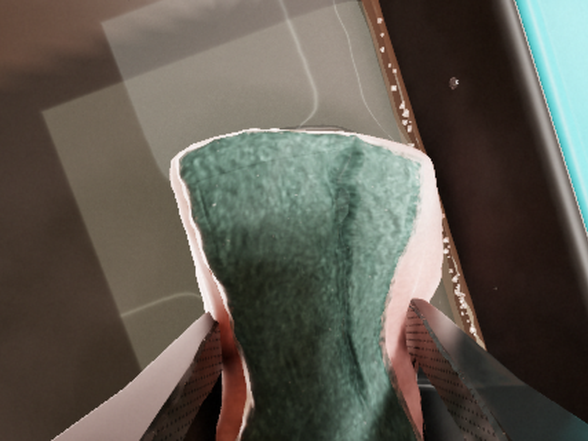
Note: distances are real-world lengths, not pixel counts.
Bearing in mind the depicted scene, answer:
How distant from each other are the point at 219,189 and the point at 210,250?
1.1cm

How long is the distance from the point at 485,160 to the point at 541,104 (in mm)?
16

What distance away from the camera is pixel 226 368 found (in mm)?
84

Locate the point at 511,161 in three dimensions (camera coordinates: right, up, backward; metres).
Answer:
(0.038, 0.010, -0.073)

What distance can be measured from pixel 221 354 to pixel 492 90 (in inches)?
2.75

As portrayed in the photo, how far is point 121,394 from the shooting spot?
62mm

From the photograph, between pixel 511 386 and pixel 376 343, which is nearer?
pixel 511 386

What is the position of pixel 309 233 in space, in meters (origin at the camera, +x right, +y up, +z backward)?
(0.003, -0.002, -0.075)

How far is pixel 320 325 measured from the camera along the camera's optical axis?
0.077 metres

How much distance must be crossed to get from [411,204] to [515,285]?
2.7cm

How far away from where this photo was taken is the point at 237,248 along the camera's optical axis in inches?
2.93

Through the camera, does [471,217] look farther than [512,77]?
Yes

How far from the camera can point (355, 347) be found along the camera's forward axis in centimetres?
8.0

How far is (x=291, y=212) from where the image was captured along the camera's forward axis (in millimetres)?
74

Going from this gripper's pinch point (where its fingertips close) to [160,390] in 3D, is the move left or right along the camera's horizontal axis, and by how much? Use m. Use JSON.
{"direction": "left", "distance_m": 0.025}

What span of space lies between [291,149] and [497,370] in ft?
0.157

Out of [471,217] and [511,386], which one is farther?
[471,217]

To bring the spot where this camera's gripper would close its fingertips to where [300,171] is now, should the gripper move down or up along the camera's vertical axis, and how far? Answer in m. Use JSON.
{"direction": "up", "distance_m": 0.032}

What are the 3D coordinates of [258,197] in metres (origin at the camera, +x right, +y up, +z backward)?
(-0.006, 0.004, -0.073)

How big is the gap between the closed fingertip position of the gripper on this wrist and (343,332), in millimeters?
20

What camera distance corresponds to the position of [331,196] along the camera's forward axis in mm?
75

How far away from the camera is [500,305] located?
8.7 centimetres

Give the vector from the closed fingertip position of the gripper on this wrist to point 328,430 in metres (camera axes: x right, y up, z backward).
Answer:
(0.000, -0.015, 0.021)

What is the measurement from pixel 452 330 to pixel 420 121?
0.153ft

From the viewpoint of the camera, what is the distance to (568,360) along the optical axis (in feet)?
0.242
